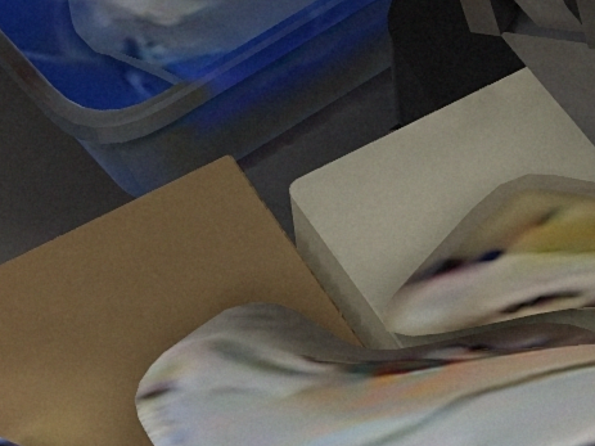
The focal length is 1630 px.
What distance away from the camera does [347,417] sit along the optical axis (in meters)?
0.436

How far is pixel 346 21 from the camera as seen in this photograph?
55.42 inches

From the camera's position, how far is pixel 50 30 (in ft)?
5.321

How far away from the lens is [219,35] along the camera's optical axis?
1531mm

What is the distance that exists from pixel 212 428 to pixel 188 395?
0.061 ft

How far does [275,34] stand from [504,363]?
0.909 meters

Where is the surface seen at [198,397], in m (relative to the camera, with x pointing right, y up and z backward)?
(-0.028, -0.049, -0.454)

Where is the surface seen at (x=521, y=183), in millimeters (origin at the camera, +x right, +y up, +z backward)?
(70, 12, -523)

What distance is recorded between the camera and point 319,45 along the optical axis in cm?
141.0

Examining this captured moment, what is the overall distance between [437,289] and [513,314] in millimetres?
25

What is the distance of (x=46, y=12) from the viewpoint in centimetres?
163.9

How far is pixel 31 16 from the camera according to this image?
1637 mm

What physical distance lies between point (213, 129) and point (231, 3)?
0.201m

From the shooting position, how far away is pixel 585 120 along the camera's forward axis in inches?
16.56

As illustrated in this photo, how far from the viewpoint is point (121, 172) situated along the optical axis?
4.625ft

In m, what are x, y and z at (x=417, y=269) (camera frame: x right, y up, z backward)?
(0.037, -0.014, -0.506)

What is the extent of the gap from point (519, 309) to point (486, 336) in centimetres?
1.4
